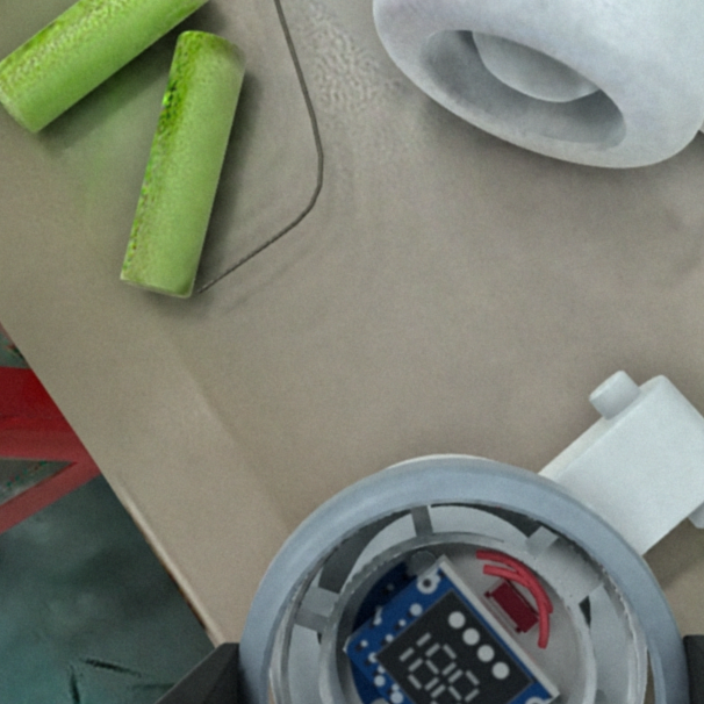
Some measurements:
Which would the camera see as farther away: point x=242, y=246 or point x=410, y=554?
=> point x=242, y=246
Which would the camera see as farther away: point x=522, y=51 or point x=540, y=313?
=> point x=540, y=313
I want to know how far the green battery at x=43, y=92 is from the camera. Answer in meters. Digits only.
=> 0.171
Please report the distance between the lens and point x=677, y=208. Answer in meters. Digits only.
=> 0.169
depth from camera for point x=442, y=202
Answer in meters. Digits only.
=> 0.174
